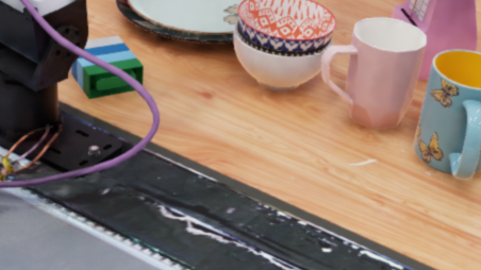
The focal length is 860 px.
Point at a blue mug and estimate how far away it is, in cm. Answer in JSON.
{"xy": [453, 105], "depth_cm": 88.6}
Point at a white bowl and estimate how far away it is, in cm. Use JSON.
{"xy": [259, 63], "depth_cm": 98.5}
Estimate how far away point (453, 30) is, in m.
1.094
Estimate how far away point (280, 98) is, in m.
1.024
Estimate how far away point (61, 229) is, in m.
0.773
